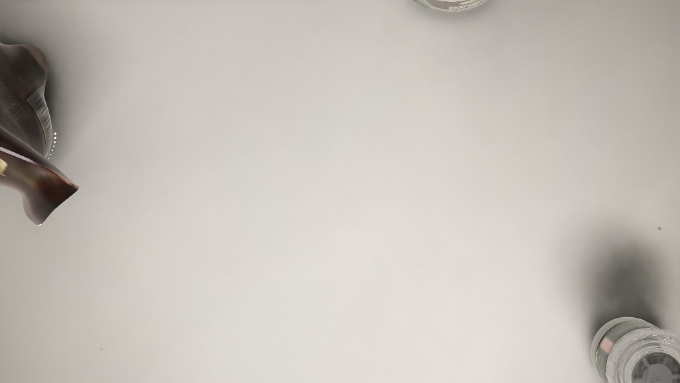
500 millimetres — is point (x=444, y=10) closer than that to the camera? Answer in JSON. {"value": false}
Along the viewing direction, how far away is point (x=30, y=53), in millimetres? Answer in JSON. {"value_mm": 956}
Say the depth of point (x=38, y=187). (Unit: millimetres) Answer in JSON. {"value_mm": 825}
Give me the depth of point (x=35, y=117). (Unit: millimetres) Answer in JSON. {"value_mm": 919}
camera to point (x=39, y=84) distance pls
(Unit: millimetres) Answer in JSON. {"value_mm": 946}
